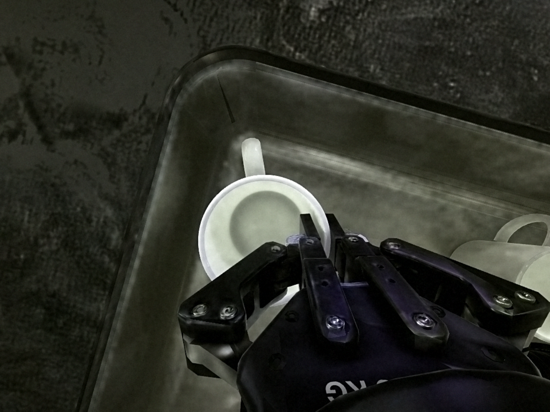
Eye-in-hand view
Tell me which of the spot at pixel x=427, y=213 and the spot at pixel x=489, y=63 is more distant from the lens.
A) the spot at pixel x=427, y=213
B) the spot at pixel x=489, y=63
A
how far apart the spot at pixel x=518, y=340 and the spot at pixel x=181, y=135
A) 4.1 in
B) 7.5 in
B
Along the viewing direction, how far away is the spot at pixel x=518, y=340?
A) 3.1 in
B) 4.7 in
A
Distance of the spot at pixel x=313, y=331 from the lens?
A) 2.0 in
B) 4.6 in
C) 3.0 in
C
